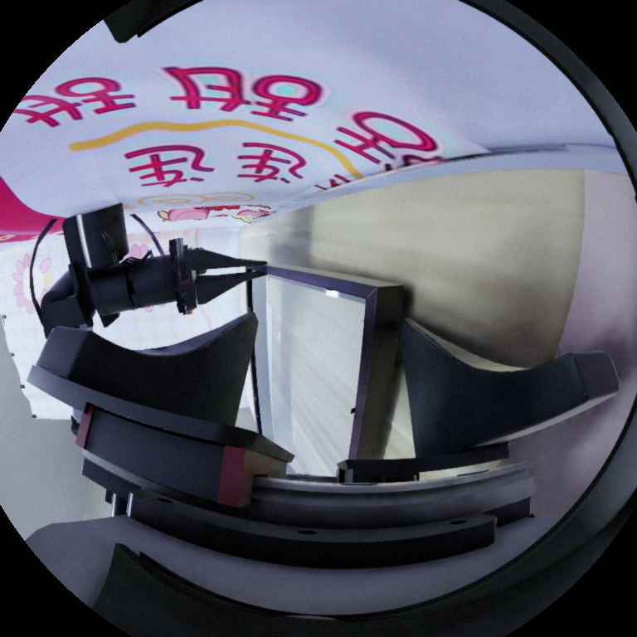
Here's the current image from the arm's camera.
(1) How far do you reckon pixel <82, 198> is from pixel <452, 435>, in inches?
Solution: 11.9 in
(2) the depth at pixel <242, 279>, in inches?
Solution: 10.0 in
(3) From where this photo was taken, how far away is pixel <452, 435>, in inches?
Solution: 3.0 in
